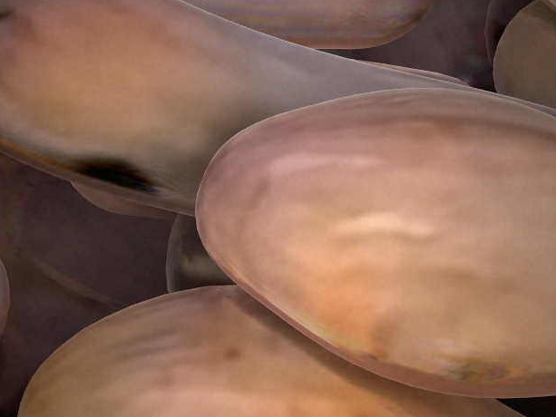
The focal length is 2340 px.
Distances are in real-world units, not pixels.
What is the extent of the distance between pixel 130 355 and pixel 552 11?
319 millimetres

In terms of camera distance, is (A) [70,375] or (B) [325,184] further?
(A) [70,375]

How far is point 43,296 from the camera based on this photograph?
42.56 inches

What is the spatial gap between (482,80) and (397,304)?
388 mm

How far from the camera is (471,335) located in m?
0.887

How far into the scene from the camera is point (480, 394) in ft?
3.023

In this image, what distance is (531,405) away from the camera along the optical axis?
111.4 cm

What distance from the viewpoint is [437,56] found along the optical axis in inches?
49.61

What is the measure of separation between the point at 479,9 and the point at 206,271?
31.0 centimetres

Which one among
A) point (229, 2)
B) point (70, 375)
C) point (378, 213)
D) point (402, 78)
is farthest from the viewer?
point (229, 2)

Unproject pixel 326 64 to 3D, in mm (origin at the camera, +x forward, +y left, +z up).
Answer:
(992, -21, 61)

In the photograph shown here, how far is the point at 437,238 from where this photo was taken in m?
0.877

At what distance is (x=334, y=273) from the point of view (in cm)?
88.5

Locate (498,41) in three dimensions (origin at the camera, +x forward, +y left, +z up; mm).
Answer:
(1219, -115, 87)

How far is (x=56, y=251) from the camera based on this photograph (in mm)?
1110

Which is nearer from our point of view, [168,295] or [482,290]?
[482,290]

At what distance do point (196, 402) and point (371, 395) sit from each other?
0.072 m

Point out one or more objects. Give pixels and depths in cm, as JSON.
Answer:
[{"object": "squash", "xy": [420, 241], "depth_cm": 87.7}]
